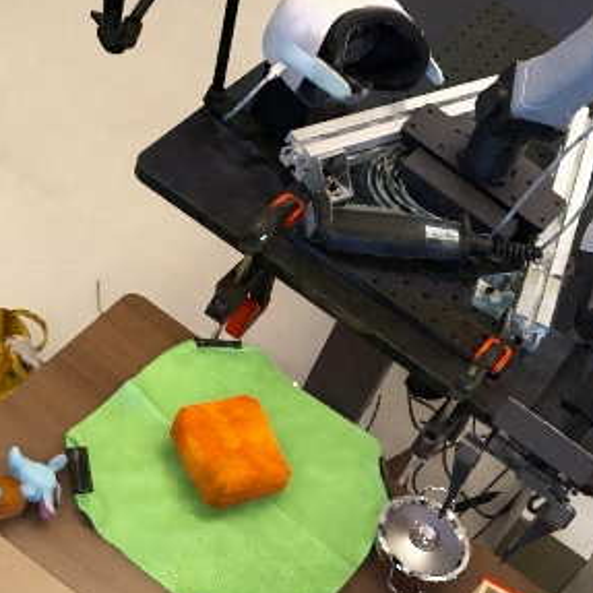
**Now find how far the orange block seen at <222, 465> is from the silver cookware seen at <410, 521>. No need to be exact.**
~20 centimeters

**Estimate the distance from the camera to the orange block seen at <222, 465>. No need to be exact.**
~128 centimeters

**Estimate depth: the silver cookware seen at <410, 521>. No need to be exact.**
~134 centimeters

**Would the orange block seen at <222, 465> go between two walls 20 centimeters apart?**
yes

